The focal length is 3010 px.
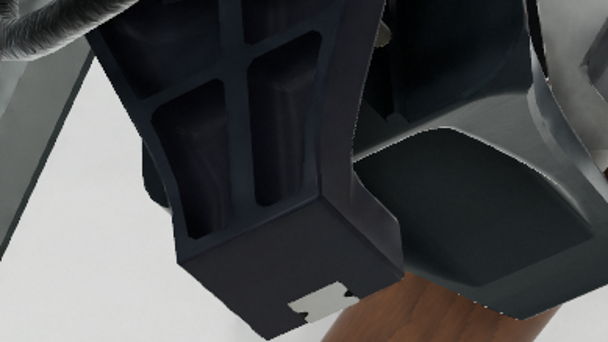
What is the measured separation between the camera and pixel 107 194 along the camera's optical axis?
0.563m

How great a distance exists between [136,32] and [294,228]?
49 millimetres

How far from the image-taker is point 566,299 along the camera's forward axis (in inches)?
17.07

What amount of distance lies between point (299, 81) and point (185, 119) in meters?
0.016

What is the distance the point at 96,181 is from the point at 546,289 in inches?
6.08

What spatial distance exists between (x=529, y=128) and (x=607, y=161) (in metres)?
0.055

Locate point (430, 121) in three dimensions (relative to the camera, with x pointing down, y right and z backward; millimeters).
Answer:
(-6, 16, -372)

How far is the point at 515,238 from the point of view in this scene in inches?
16.54

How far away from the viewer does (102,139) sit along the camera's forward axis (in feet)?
1.888

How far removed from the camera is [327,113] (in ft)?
1.138

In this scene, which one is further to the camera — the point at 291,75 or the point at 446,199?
the point at 446,199

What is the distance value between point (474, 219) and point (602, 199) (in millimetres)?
18

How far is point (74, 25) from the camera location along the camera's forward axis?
34.0 cm

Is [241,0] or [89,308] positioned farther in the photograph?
[89,308]

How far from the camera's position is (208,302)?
538 mm

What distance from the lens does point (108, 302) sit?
1.772ft

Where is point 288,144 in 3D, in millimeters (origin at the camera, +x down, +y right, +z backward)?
(-3, -2, -353)

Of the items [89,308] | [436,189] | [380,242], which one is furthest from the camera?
[89,308]

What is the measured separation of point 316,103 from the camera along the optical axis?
347 mm

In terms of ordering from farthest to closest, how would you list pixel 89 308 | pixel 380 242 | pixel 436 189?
pixel 89 308
pixel 436 189
pixel 380 242

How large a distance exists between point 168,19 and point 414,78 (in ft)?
0.104

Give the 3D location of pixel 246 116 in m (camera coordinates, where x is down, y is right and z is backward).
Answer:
(-0.006, -0.007, -0.352)
